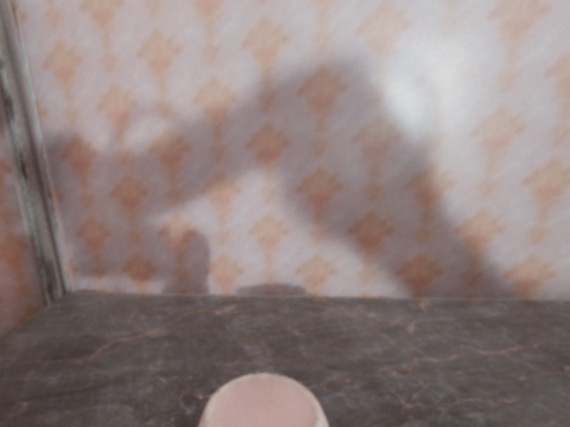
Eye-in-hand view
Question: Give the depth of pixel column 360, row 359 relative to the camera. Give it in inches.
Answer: 13.5 inches.

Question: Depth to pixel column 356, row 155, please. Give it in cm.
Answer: 47.1 centimeters.

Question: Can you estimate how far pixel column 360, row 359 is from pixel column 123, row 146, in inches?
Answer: 16.7 inches.

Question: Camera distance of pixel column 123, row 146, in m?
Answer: 0.478 meters.

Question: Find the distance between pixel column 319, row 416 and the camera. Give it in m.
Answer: 0.139 meters.

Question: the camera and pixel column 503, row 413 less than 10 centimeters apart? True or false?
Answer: False.

